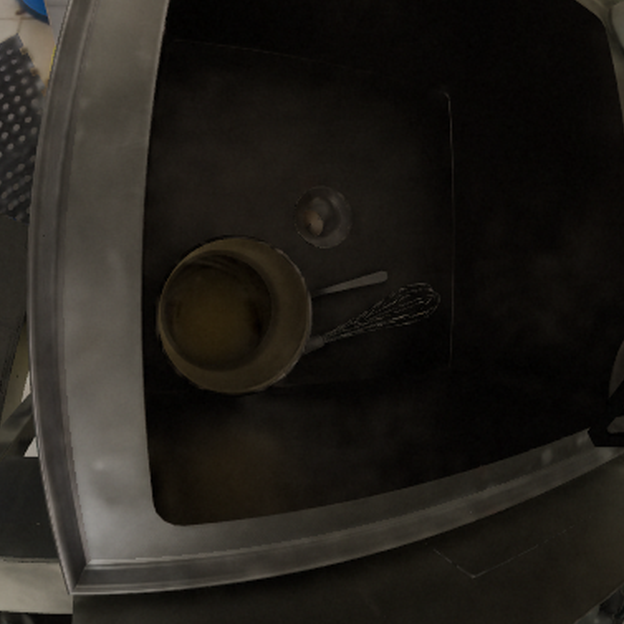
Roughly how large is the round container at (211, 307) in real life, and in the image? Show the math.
Real size: about 18.0 cm
Edges: (233, 235), (233, 396)
Size in the image = 396 - 235 = 161 px
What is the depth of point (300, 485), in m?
0.312
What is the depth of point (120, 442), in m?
0.229
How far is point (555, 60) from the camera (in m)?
0.511
